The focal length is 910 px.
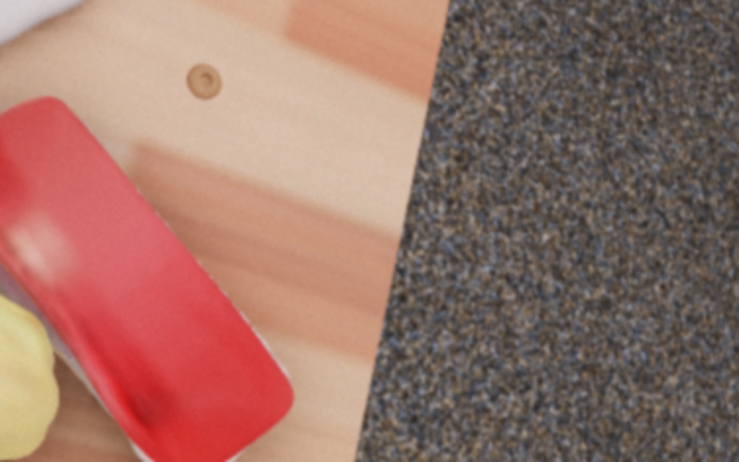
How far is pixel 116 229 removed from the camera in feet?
0.487

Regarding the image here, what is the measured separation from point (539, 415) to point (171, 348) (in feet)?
2.551

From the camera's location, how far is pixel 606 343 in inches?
37.10

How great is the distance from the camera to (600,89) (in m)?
0.985

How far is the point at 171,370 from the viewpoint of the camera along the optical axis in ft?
0.494

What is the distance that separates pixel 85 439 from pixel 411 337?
0.676 meters

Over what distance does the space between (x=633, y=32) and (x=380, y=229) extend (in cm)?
89.3

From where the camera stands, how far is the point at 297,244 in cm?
18.8

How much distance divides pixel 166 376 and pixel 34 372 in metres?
0.023

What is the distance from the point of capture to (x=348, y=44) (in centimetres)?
20.1

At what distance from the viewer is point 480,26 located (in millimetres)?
916

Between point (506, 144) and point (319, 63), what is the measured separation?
2.400 ft

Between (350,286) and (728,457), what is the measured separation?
92.2 cm

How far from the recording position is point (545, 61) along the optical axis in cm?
95.2

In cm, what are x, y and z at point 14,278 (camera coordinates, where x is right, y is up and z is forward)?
(-5.7, -0.8, 14.2)

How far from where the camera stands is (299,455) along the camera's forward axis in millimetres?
181

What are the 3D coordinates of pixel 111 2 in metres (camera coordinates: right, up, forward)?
(-0.051, 0.045, 0.174)

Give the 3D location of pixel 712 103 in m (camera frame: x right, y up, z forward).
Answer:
(0.373, 0.140, 1.067)

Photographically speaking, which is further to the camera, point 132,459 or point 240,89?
point 240,89
